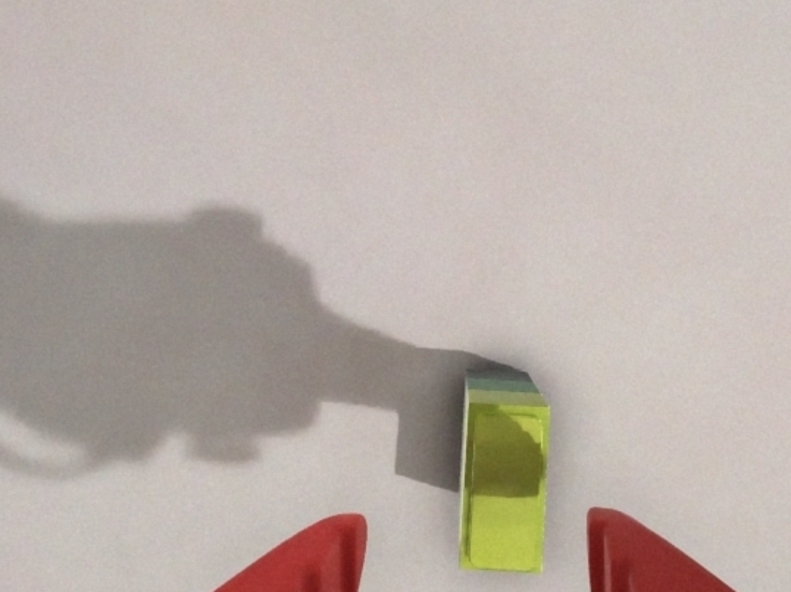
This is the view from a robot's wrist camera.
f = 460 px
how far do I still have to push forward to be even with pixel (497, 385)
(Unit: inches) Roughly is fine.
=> around 1 inch
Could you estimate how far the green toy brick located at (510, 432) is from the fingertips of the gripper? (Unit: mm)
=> around 19 millimetres
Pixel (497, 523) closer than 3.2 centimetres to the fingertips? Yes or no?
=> yes
